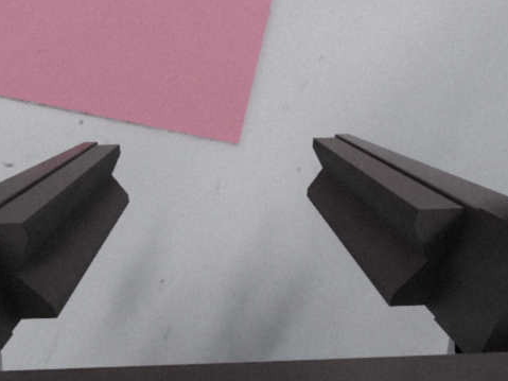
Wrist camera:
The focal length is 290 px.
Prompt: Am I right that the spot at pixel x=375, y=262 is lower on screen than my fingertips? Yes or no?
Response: Yes.

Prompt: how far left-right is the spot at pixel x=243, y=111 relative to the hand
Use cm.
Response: About 2.2cm to the right, I think.

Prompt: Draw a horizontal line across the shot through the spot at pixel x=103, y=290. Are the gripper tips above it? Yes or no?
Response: Yes.

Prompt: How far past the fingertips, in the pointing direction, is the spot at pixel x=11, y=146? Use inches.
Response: Estimated 5.0in.

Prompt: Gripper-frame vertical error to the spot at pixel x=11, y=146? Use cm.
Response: It's 2.3cm down.

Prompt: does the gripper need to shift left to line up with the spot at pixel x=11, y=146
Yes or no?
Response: yes

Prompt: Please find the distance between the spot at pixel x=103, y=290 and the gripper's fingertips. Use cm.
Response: 17.0cm in a straight line.

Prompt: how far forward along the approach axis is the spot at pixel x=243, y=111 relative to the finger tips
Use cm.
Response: About 12.4cm, forward only.

